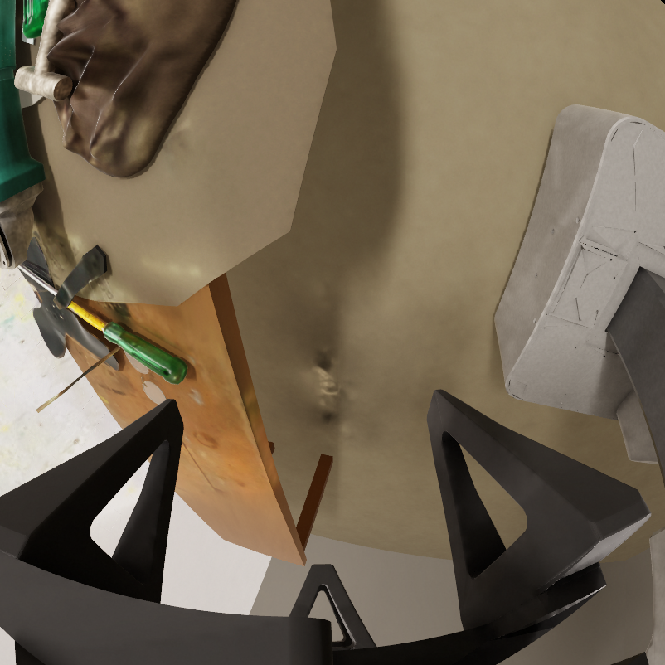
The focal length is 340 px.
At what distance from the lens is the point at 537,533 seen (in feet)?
0.171

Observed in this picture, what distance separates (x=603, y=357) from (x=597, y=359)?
1.1cm

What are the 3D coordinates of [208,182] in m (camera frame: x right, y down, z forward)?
(-0.086, -0.107, 0.214)

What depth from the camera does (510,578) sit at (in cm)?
5.7

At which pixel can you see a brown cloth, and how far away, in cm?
[114,46], 12.2 cm

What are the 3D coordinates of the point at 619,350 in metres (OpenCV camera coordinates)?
(0.419, 0.021, 0.370)

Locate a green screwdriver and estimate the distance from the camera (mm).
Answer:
(173,369), 334 mm

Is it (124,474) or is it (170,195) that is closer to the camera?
(124,474)

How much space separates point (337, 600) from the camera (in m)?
0.166

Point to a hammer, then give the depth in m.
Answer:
(43, 70), 0.125 m

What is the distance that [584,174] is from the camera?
0.325 meters

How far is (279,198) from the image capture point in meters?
0.234

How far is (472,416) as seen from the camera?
0.087 meters

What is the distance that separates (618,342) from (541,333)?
12.8 centimetres

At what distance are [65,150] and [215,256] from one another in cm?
18.5

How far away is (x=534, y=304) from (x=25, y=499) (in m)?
0.577

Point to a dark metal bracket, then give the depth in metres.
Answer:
(90, 262), 0.278 metres

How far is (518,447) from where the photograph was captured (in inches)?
2.66

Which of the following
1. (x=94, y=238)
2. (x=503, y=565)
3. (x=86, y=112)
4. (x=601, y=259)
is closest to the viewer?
(x=503, y=565)

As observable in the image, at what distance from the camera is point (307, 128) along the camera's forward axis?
0.204m

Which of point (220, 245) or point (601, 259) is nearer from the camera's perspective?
point (220, 245)
